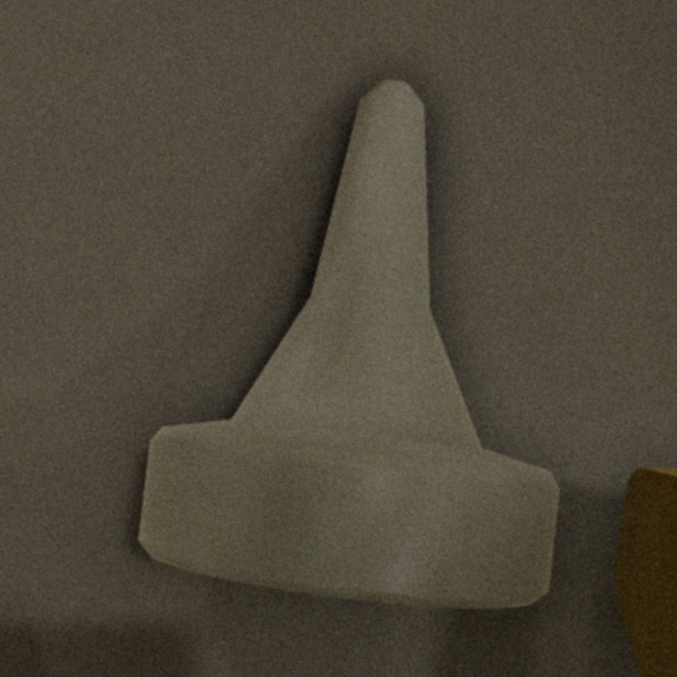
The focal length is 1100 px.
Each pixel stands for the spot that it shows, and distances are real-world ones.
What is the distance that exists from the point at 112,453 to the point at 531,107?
0.201 ft

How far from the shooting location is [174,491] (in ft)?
0.317

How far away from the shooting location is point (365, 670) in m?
0.141

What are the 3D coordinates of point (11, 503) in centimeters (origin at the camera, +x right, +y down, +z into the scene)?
(-4.0, 2.0, 13.1)

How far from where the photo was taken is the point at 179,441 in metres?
0.098

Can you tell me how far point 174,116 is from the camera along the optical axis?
0.380 ft

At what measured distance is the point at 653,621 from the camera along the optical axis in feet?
0.337

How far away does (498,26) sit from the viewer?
0.114 meters

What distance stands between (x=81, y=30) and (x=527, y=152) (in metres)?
0.048

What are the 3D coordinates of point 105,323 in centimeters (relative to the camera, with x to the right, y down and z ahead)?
(-2.6, -0.2, 12.3)

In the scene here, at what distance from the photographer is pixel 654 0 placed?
114 millimetres

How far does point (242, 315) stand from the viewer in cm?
12.4

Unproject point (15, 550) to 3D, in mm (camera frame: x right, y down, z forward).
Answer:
(-40, 26, 133)

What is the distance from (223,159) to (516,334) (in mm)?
38

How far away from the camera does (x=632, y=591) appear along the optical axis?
10.8 cm
